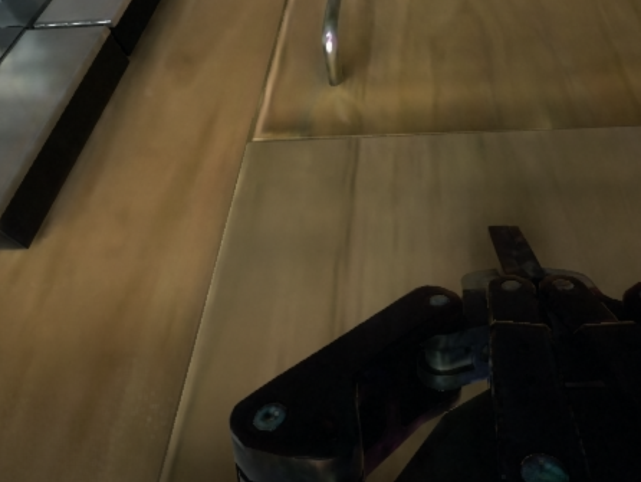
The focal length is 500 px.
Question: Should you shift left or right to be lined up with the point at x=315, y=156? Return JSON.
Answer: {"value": "left"}

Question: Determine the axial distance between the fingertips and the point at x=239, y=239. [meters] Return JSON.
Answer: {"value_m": 0.017}

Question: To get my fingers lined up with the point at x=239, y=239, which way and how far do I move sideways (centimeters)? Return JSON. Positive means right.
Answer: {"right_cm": -9.5}

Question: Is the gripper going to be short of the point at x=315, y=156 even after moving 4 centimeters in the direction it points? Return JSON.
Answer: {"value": true}

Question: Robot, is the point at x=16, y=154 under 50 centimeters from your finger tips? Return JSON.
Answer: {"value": true}

